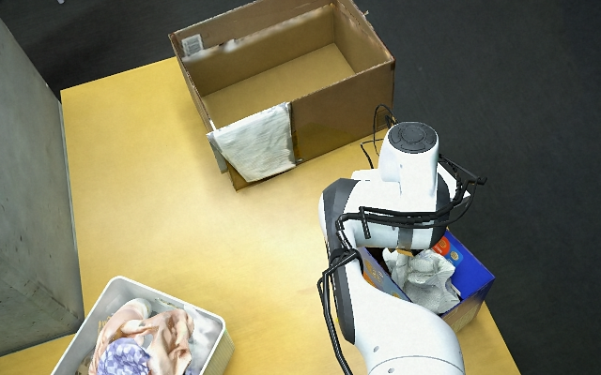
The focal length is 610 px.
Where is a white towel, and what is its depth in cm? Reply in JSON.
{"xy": [244, 149], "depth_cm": 144.4}
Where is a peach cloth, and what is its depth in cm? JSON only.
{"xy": [167, 356], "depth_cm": 116.1}
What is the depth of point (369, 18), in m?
2.891
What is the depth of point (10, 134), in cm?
138.0
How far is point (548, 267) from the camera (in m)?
2.168
